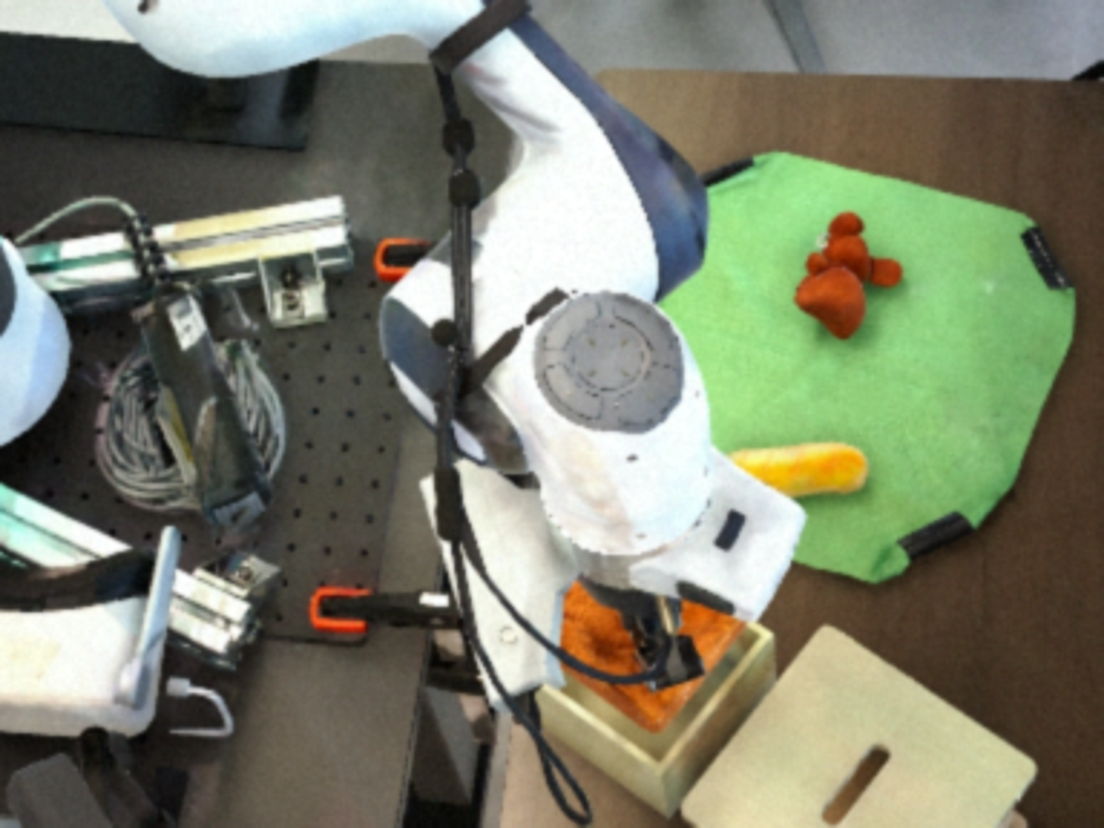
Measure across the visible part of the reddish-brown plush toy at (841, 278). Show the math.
Physical span ≈ 6.3 cm
Edge pixels: (810, 315), (868, 248)
Span in pixels = √((868 - 810)² + (315 - 248)²) = 89 px
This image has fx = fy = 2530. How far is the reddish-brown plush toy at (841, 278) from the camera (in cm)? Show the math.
Distance = focal length · physical span / span in pixels = 2530 · 6.3 / 89 = 179.1 cm
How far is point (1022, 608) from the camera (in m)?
1.615
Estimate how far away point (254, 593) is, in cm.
165.8
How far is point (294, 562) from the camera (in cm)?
169.5
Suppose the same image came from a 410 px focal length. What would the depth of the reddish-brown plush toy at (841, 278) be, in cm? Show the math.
Distance = focal length · physical span / span in pixels = 410 · 6.3 / 89 = 29.0 cm
